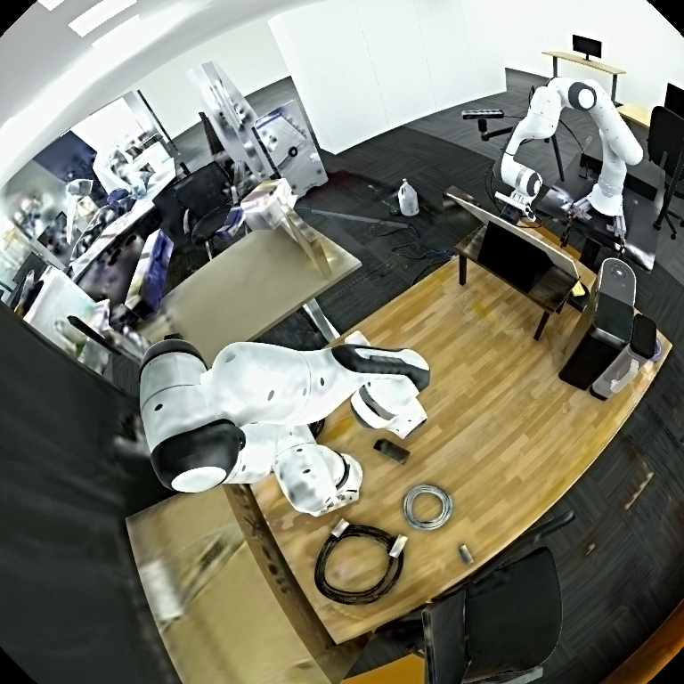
Say which is nearer to the lens: the water tank seen at (619, 374) or the small table stand seen at (557, 285).
A. the small table stand
B. the water tank
Answer:
B. the water tank
Say which is nearer to the lens: the grey cable coil seen at (415, 523) or the coffee machine seen at (606, 333).
A. the grey cable coil
B. the coffee machine
Answer:
B. the coffee machine
Say which is nearer to the lens: the chair seen at (496, 609) or the point at (403, 279).
A. the chair seen at (496, 609)
B. the point at (403, 279)
Answer:
A. the chair seen at (496, 609)
Say which is nearer to the lens: the point at (386, 197) or the whiteboard seen at (504, 240).
A. the point at (386, 197)
B. the whiteboard seen at (504, 240)
Answer:
B. the whiteboard seen at (504, 240)
Say which is nearer to the lens: the point at (232, 522) or the black coiled cable seen at (340, 598).
A. the point at (232, 522)
B. the black coiled cable seen at (340, 598)
Answer:
B. the black coiled cable seen at (340, 598)
How far does the camera sit from the point at (337, 552)?
A. 78.8 centimeters
B. 125.3 centimeters
Answer:
A. 78.8 centimeters
depth from camera for the point at (517, 598)
A. 38.2 centimeters
B. 72.1 centimeters
Answer:
B. 72.1 centimeters
Depth of the point at (264, 555) from the viewer?
A. 50.0 centimeters
B. 80.6 centimeters
C. 130.0 centimeters
D. 31.0 centimeters
Answer:
B. 80.6 centimeters
